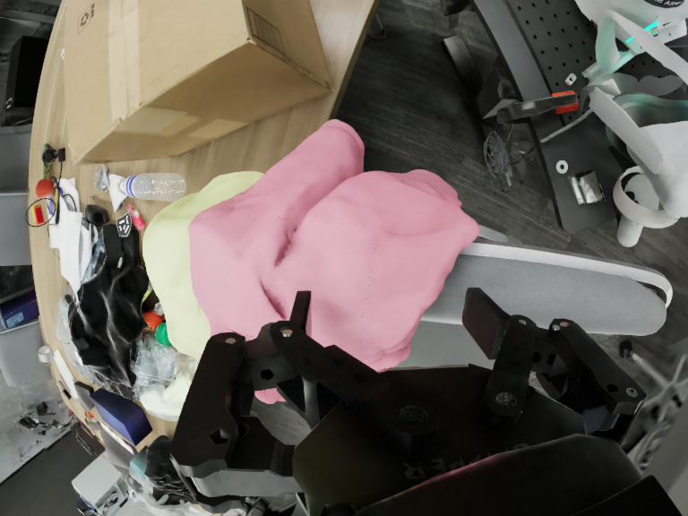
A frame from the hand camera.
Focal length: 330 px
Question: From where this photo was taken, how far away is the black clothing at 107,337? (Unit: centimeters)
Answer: Approximately 71.3 centimeters.

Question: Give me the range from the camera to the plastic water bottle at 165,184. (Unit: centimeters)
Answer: It's roughly 55.9 centimeters from the lens.

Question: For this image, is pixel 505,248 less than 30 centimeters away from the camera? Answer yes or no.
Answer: yes

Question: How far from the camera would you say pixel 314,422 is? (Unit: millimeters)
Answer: Roughly 95 millimeters.

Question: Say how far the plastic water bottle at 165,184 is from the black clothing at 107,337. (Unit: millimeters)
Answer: Roughly 497 millimeters in a straight line.

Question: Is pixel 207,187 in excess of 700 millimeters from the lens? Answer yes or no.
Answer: no

